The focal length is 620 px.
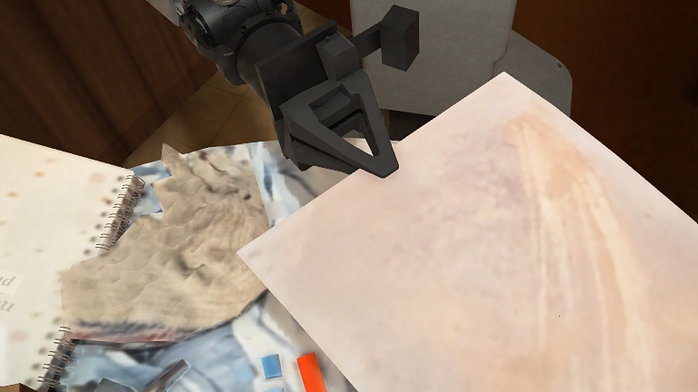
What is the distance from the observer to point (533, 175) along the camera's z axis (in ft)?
1.34

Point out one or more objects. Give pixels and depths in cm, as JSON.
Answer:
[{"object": "bright orange strip", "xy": [309, 377], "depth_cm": 51.9}, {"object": "beige cloth rag", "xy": [168, 280], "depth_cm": 53.7}]

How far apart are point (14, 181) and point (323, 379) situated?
356 mm

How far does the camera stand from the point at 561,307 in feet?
1.21

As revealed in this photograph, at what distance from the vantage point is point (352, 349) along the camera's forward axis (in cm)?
35.8

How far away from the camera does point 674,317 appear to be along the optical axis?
36.6cm

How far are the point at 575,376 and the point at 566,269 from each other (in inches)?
2.49

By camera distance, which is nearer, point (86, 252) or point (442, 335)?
point (442, 335)

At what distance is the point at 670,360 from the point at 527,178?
0.14 metres

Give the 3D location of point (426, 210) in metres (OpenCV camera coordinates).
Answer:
(0.050, 0.009, 0.400)

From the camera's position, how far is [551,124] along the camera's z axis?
42.9 cm

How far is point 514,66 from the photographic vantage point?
114.3 cm

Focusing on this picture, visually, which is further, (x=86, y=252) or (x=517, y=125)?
(x=86, y=252)

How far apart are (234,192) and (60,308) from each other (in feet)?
0.59

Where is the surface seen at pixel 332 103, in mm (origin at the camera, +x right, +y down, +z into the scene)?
(-12, -65, 439)

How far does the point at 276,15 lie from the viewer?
48.1cm

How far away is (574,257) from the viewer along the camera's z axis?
38.2 cm

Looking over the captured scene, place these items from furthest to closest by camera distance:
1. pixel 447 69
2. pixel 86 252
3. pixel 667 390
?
pixel 447 69, pixel 86 252, pixel 667 390
